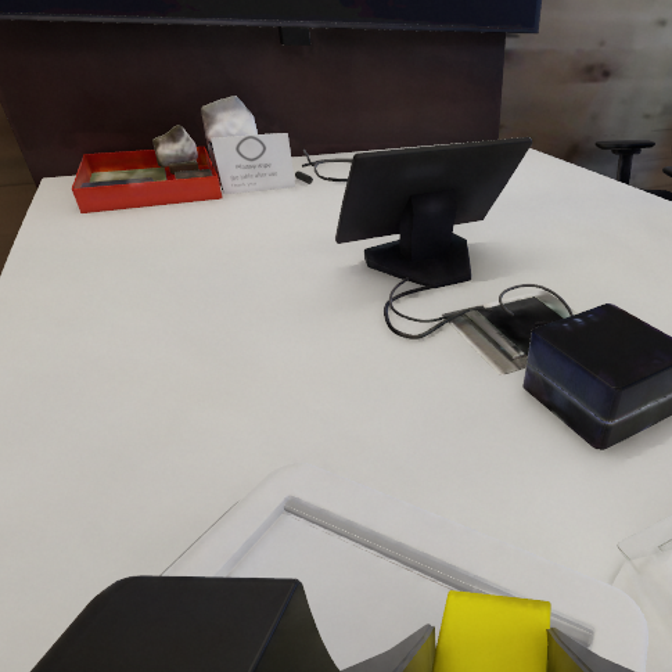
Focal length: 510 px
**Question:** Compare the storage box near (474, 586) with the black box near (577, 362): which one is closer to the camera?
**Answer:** the storage box

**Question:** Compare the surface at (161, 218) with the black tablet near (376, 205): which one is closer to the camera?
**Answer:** the black tablet near (376, 205)

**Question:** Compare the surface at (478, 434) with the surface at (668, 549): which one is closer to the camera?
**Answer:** the surface at (668, 549)

